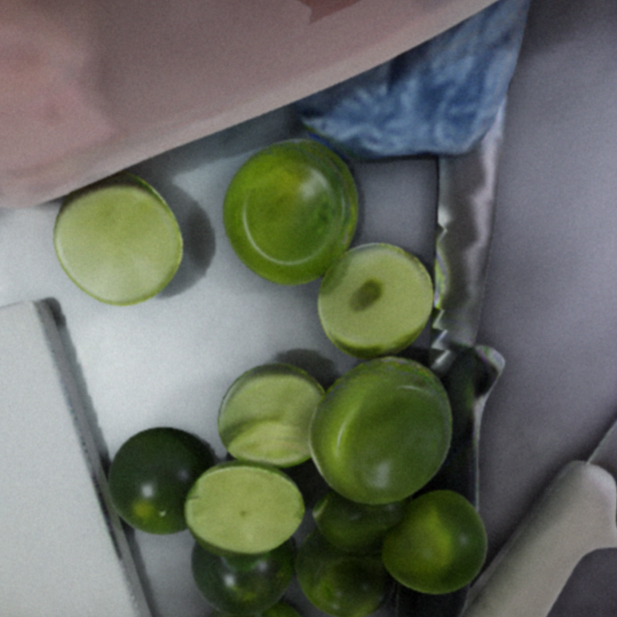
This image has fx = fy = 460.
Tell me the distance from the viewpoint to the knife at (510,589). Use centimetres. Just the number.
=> 17.8
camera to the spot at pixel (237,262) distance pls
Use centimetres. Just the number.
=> 18.2
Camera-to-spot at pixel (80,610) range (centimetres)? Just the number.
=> 16.5
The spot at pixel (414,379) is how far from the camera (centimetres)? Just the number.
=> 15.6
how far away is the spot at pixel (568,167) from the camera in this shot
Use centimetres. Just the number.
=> 19.5
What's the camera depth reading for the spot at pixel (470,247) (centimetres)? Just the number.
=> 18.6
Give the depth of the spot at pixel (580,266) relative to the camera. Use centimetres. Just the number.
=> 19.7
